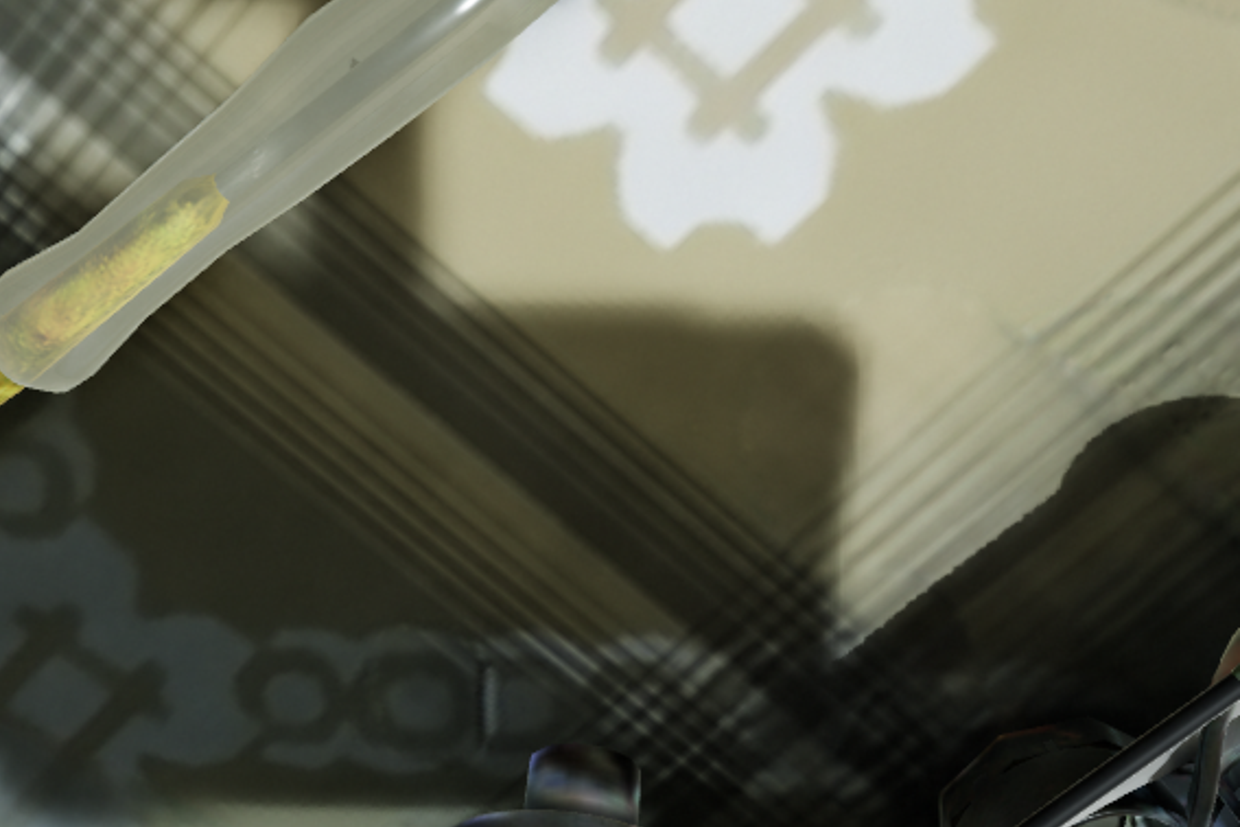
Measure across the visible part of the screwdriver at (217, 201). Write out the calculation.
Real span ≈ 1.2 cm
Opposite edges: (174, 146), (246, 238)
Span in the image = √((246 - 174)² + (238 - 146)²) = 117 px
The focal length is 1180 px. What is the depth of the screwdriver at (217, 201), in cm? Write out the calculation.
Depth = focal length · real span / span in the image = 1180 · 1.2 / 117 = 12.1 cm
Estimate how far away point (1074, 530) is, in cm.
14.7
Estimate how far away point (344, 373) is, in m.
0.144
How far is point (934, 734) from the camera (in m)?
0.157
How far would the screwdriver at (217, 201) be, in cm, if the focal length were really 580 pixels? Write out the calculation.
Depth = focal length · real span / span in the image = 580 · 1.2 / 117 = 5.9 cm
